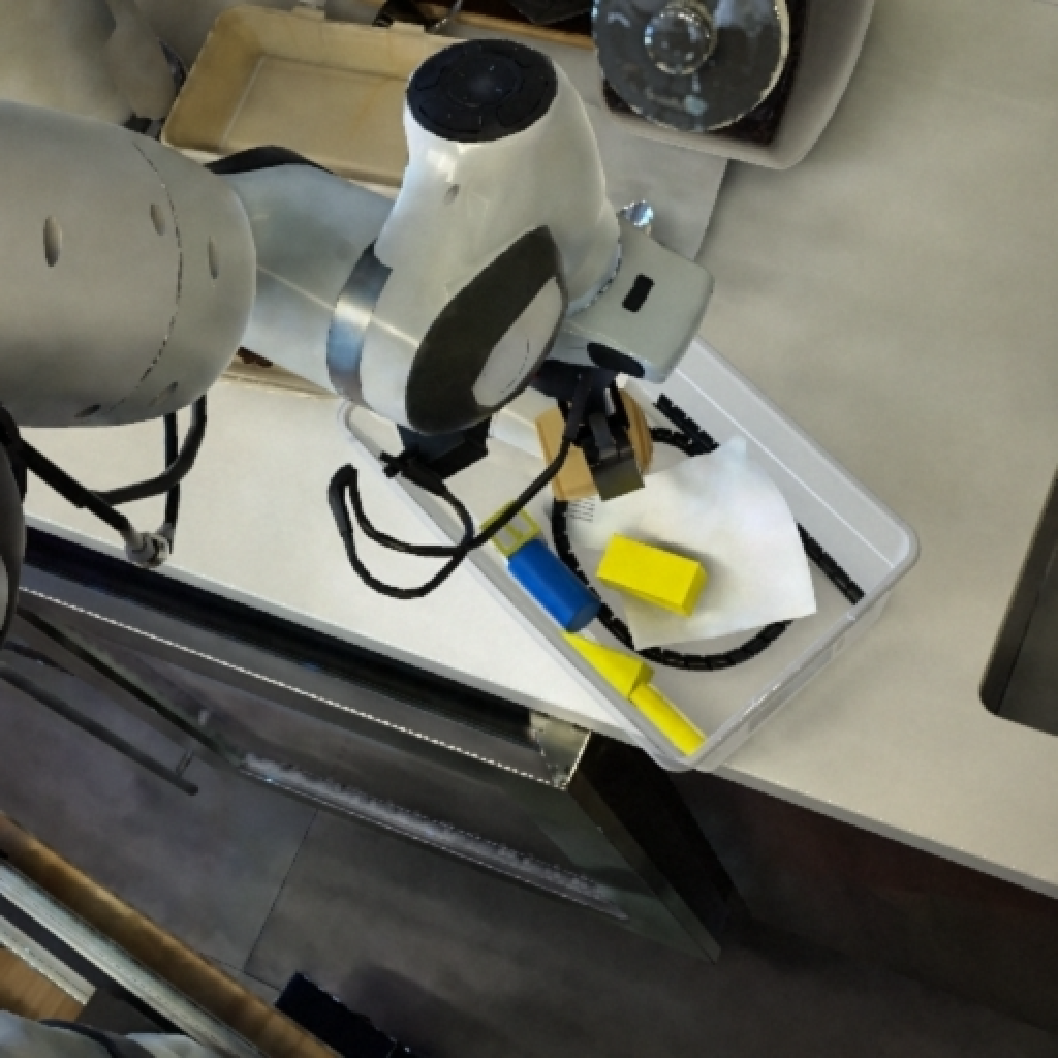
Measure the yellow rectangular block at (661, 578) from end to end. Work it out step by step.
Real size: about 6.5 cm
Endpoints: (603, 557), (700, 592)
Size in pixels = sqrt((700 - 603)^2 + (592 - 557)^2) = 103 px
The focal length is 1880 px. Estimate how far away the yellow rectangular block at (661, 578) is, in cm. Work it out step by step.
Distance = focal length * real size / size in pixels = 1880 * 6.5 / 103 = 118.6 cm
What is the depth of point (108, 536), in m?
1.315
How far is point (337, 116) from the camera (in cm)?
140.0
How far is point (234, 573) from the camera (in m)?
1.282
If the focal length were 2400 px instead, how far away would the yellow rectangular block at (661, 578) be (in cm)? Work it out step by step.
Distance = focal length * real size / size in pixels = 2400 * 6.5 / 103 = 151.5 cm
